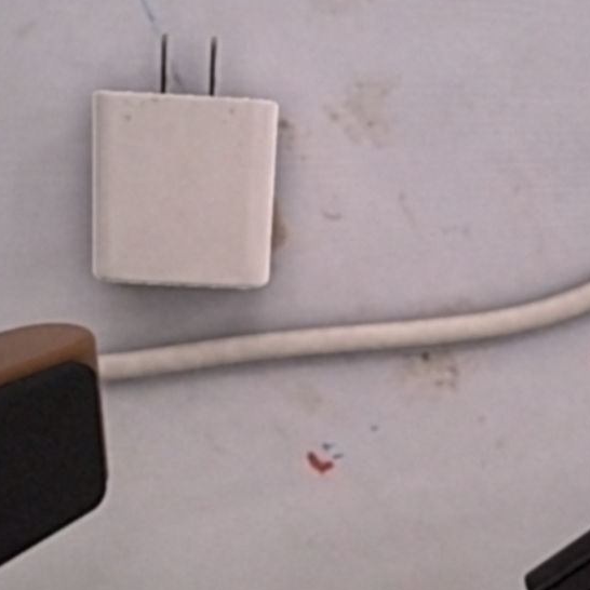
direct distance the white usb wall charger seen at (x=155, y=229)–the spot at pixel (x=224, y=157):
1.0 inches
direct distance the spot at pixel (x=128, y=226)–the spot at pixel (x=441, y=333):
3.8 inches
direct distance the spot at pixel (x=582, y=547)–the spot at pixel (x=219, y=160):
4.4 inches
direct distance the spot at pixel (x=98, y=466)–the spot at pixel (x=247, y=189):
3.6 inches
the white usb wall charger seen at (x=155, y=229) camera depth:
6.4 inches
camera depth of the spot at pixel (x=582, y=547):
4.1 inches
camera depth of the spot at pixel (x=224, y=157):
6.3 inches
